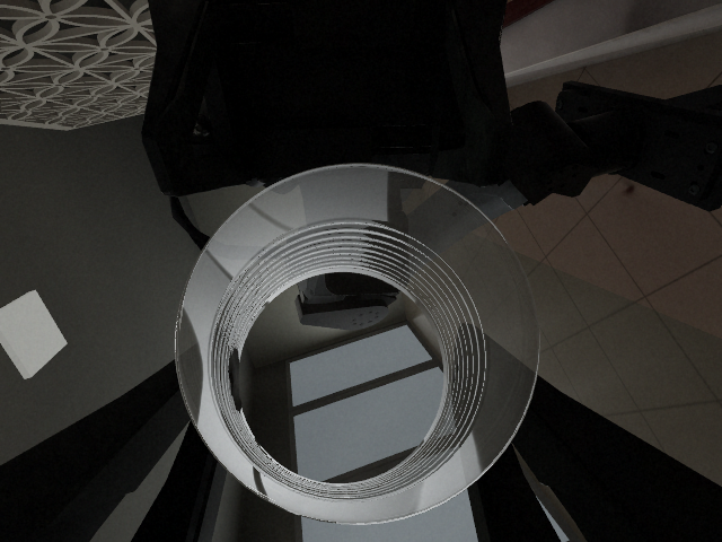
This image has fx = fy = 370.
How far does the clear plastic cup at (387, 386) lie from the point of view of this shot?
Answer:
44 mm.
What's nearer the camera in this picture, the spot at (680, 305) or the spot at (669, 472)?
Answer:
The spot at (669, 472).
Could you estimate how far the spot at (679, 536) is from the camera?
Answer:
39 mm.
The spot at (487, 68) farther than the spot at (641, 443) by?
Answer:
34 mm.
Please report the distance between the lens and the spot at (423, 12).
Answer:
128 mm.
